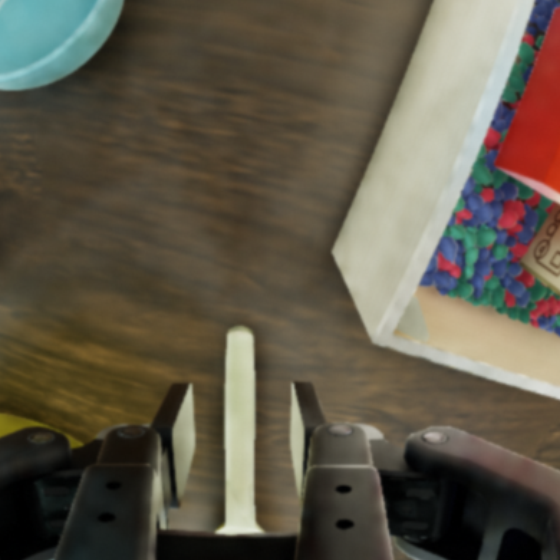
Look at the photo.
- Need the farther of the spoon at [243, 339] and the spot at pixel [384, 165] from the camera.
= spoon at [243, 339]
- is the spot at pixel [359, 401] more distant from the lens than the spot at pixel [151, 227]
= Yep
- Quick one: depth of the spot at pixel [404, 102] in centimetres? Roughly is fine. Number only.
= 13
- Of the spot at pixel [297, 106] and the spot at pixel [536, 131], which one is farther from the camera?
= spot at pixel [297, 106]
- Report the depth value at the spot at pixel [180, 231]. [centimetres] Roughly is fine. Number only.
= 15
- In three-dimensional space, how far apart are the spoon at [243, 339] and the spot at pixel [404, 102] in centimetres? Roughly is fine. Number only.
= 9
